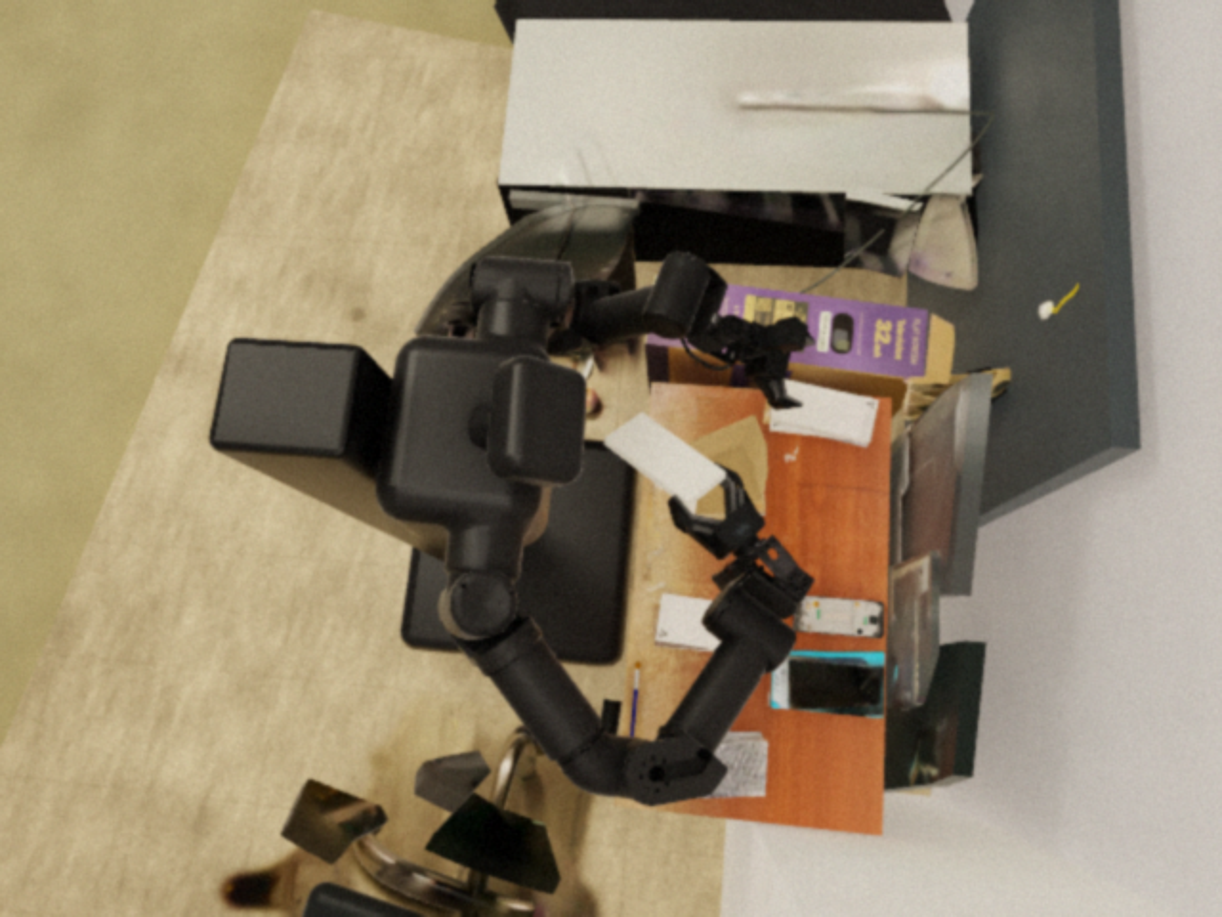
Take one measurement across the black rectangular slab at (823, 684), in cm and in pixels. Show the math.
Physical span ≈ 15.3 cm
Endpoints: (789, 684), (880, 684)
Apparent span = 880 − 789 = 91 px
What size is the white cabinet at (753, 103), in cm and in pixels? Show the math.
Physical span ≈ 99.9 cm
Endpoints: (508, 98), (969, 109)
Apparent span = √((969 − 508)² + (109 − 98)²) = 461 px
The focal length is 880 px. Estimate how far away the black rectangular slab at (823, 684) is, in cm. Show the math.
Distance from the camera = focal length × physical span / apparent span = 880 × 15.3 / 91 = 148.0 cm
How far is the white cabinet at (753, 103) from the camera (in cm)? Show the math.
Distance from the camera = focal length × physical span / apparent span = 880 × 99.9 / 461 = 190.7 cm
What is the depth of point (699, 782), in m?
1.116
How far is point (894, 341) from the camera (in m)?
1.652
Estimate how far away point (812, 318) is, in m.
1.669
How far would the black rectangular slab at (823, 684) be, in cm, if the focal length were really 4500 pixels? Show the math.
Distance from the camera = focal length × physical span / apparent span = 4500 × 15.3 / 91 = 756.6 cm
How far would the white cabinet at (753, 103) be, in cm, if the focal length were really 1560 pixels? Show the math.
Distance from the camera = focal length × physical span / apparent span = 1560 × 99.9 / 461 = 338.1 cm
